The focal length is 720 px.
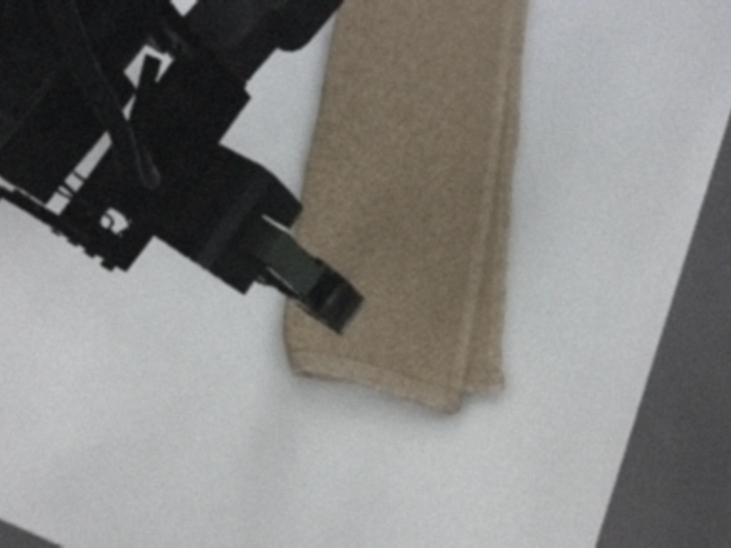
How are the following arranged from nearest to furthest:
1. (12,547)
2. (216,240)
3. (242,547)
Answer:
(216,240)
(242,547)
(12,547)

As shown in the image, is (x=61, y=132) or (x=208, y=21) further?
(x=208, y=21)

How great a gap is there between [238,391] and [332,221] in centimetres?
15.3

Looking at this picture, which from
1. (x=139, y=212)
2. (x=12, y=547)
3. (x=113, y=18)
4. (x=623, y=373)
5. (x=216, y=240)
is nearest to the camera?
(x=113, y=18)

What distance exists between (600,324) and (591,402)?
65mm

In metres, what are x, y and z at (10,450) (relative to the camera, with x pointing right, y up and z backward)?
(-0.262, -0.130, -0.541)

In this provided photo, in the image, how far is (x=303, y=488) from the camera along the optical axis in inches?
21.39

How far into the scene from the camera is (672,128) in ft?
2.078

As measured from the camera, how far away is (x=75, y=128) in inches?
10.51

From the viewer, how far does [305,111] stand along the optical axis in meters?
0.621

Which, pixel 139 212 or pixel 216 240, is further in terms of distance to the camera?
pixel 216 240

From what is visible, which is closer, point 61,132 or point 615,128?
point 61,132

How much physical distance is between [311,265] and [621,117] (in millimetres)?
384

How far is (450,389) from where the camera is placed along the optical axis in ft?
1.817

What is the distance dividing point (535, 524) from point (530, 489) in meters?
0.025

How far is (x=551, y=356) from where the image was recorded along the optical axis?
0.577 m

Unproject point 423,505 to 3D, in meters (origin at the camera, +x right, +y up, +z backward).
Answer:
(0.044, -0.175, -0.544)

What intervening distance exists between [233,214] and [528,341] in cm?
32.2

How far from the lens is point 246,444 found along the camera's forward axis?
1.803 feet

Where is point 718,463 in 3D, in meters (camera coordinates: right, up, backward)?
(0.676, -0.363, -1.354)

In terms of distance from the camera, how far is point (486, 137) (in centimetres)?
61.3

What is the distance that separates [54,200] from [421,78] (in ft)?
1.057

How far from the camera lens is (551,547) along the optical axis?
540 millimetres
